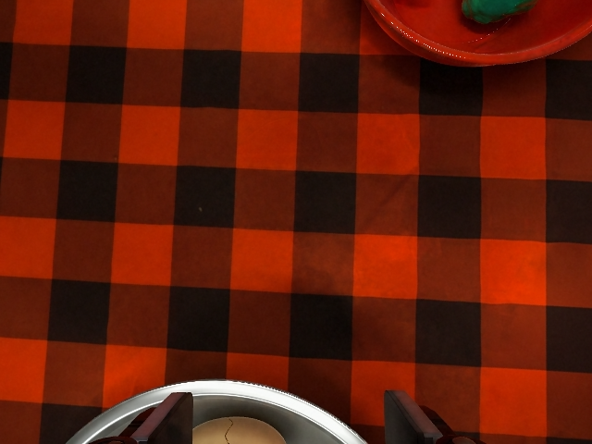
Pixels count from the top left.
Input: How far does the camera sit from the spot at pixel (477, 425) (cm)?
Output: 25.2 centimetres
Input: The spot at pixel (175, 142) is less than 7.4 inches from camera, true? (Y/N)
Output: N
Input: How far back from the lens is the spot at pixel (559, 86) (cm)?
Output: 26.3 centimetres
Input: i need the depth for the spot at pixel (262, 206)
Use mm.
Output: 266 millimetres
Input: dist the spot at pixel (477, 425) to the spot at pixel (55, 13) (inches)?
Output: 15.4 inches
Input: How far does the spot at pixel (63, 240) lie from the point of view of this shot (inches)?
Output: 10.6 inches
